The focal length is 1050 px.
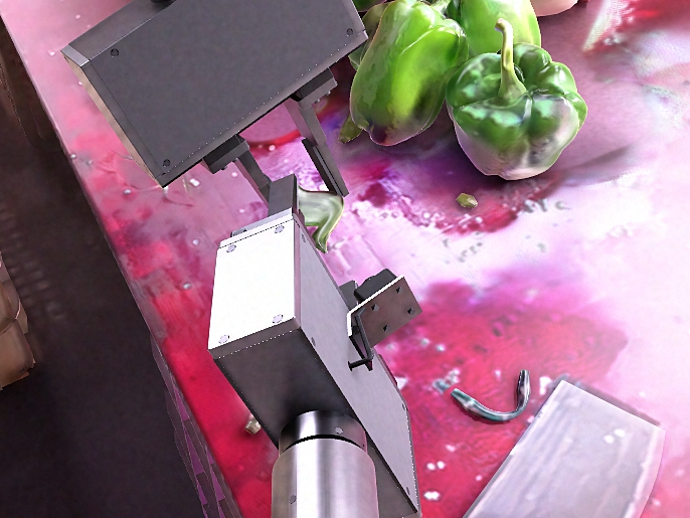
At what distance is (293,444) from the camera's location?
1.588ft

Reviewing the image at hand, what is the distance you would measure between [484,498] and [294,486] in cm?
22.6

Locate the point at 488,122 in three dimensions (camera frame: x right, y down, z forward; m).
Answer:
(0.105, -0.100, 0.771)

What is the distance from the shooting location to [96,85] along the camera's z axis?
55.1 cm

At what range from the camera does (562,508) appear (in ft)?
2.134

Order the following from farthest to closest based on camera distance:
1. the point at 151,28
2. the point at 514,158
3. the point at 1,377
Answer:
the point at 1,377, the point at 514,158, the point at 151,28

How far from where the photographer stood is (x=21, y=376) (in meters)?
1.129

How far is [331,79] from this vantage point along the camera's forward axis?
62.0 cm

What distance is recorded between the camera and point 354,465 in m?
0.468

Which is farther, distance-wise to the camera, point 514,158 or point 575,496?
point 514,158

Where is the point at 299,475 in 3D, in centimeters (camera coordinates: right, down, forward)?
(-2.0, 9.5, 46.1)

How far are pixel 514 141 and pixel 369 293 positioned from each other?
0.259m

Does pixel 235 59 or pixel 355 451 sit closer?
pixel 355 451

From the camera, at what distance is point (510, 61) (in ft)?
2.487

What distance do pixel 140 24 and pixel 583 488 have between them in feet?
1.265

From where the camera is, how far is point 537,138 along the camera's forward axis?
767mm

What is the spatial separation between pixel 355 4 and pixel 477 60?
156 mm
